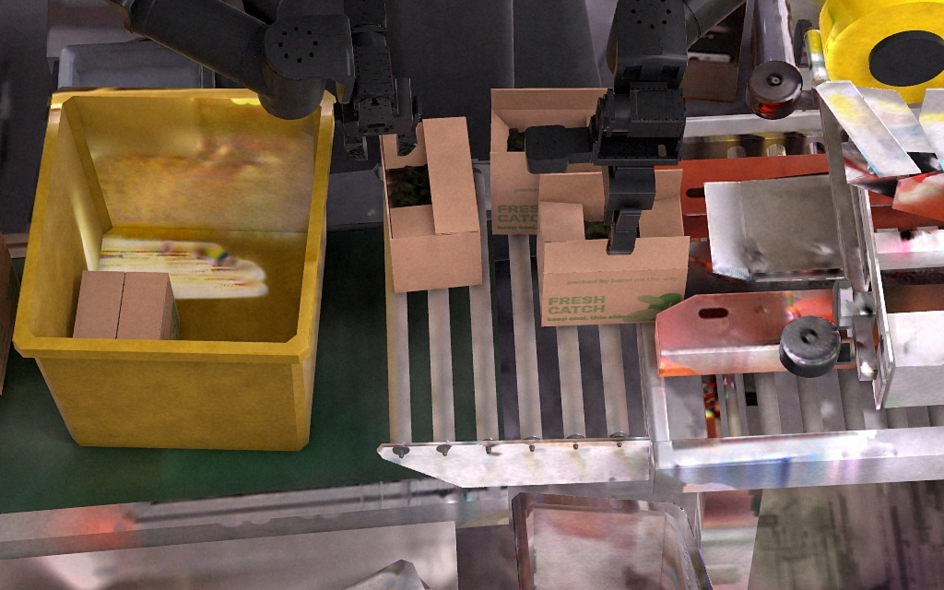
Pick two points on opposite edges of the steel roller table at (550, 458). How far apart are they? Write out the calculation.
Physical size ≈ 30.5 cm
Opposite edges: (402, 465), (648, 455)
Size in the image = √((648 − 402)² + (465 − 455)²) = 246 px
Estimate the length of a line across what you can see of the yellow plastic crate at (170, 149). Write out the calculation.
Physical size ≈ 46.5 cm
Opposite edges: (158, 448), (183, 87)
Size in the image = √((183 − 158)² + (448 − 87)²) = 362 px
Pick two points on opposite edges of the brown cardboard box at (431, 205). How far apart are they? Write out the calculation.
Physical size ≈ 21.6 cm
Opposite edges: (422, 119), (440, 288)
Size in the image = √((440 − 422)² + (288 − 119)²) = 170 px
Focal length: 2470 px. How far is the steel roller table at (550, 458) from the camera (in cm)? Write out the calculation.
Distance from the camera = focal length × physical size / size in the image = 2470 × 30.5 / 246 = 306.2 cm
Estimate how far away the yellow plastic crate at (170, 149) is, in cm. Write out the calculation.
Distance from the camera = focal length × physical size / size in the image = 2470 × 46.5 / 362 = 317.3 cm
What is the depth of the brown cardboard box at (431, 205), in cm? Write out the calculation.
Distance from the camera = focal length × physical size / size in the image = 2470 × 21.6 / 170 = 313.8 cm
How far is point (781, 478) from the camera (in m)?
3.036
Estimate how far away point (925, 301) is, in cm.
303.9
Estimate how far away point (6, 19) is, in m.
4.117
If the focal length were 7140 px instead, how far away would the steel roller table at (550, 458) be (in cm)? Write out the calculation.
Distance from the camera = focal length × physical size / size in the image = 7140 × 30.5 / 246 = 885.2 cm
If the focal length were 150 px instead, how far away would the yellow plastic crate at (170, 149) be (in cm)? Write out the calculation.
Distance from the camera = focal length × physical size / size in the image = 150 × 46.5 / 362 = 19.3 cm
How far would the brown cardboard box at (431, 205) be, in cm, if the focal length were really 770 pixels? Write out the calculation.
Distance from the camera = focal length × physical size / size in the image = 770 × 21.6 / 170 = 97.8 cm
